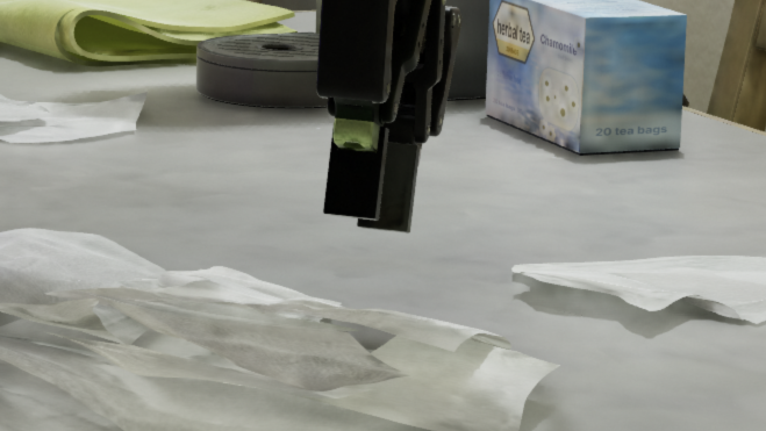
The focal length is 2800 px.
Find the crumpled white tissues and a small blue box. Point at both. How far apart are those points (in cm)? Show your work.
Crumpled white tissues: at (222, 292), depth ≈ 113.9 cm
Small blue box: at (585, 95), depth ≈ 159.3 cm
Difference in the image plane ≈ 16.1 cm
Depth difference = 159.3 − 113.9 = 45.4 cm
Total distance = √(difference in the image plane² + depth difference²) = √(16.1² + 45.4²) = 48.2 cm
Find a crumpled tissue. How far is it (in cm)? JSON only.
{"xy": [752, 295], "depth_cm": 127.5}
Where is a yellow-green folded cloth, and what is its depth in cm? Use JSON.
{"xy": [43, 16], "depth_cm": 181.4}
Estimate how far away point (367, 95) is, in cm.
110.5
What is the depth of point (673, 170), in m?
1.57
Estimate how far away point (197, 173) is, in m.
1.50
